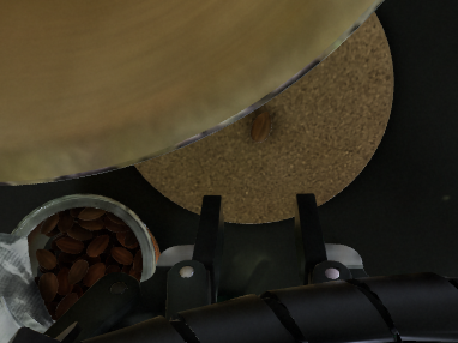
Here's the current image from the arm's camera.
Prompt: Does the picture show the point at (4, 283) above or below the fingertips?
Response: below

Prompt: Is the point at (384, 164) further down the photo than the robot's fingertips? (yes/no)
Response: no

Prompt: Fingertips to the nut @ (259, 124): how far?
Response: roughly 0.108 metres

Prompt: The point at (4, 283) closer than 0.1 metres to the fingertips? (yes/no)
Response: no

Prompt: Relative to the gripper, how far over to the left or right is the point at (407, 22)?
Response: right: 0.091 metres

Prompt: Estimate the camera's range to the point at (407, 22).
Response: roughly 0.262 metres

